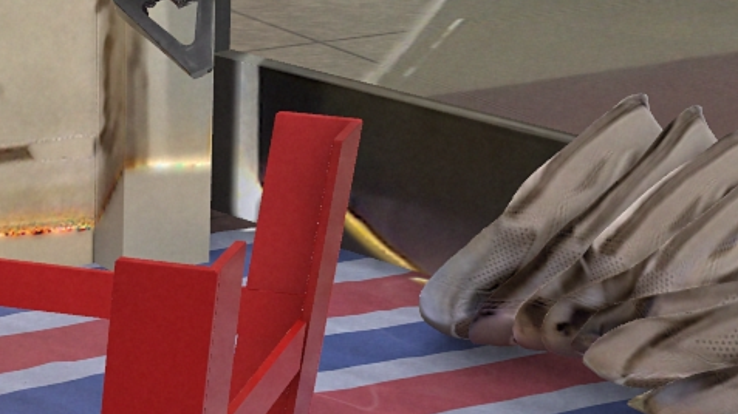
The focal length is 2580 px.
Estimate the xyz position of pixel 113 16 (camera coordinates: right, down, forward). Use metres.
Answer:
(-0.199, -0.149, 2.002)

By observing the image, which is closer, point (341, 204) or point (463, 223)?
point (341, 204)

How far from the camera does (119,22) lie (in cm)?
199.6

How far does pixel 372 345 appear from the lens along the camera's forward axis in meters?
1.918

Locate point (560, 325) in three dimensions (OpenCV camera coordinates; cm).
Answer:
(13.4, 8.3, 180.8)

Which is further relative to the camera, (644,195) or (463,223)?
(463,223)

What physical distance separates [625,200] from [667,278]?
7.0 cm

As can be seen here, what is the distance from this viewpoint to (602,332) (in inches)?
69.81

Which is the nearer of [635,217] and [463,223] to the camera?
[635,217]

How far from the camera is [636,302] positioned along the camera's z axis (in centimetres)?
172.4

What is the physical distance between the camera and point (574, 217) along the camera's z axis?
1750mm

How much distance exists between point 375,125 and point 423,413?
13.48 inches

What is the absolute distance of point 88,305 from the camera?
53.33 inches

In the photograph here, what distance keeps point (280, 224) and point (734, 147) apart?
492 mm

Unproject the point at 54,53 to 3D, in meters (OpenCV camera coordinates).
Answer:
(-0.245, -0.120, 2.008)

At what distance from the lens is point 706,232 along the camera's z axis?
1.679 meters

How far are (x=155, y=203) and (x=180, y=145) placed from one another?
5.0 cm

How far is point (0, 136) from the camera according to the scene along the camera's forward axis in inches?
78.68

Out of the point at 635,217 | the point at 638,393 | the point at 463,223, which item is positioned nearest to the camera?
the point at 635,217

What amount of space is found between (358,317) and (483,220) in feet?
0.410

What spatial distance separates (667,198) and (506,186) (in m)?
0.290

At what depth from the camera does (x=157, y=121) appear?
202.9 centimetres

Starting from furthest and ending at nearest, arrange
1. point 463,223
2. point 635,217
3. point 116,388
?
point 463,223
point 635,217
point 116,388
